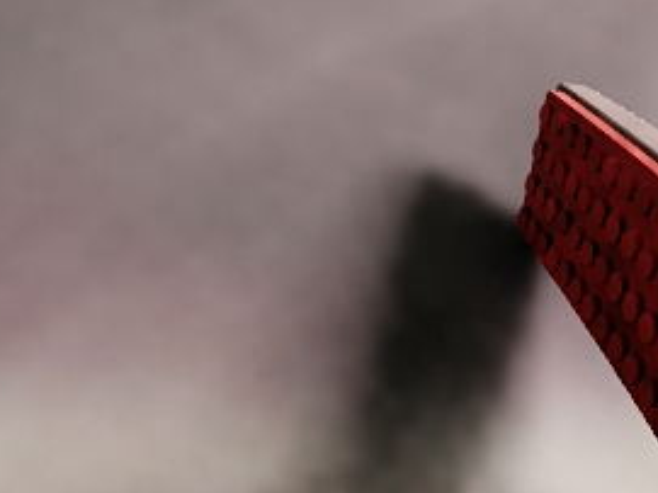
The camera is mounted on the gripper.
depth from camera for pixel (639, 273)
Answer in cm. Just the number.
6.8
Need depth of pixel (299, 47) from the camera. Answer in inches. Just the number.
4.7
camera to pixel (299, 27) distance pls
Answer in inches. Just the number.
4.9
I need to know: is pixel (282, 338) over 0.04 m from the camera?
yes
